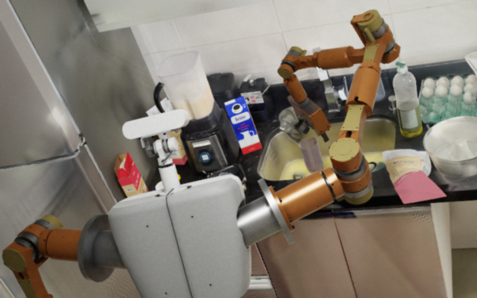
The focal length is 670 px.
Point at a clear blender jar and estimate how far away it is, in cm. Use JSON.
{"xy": [179, 87], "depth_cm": 218.6}
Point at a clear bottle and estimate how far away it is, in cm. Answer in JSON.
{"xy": [407, 123], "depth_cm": 216.6}
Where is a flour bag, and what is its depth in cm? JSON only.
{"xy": [410, 184], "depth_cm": 192.6}
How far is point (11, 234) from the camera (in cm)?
234.0
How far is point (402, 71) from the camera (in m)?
2.071
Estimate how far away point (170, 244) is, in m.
1.519
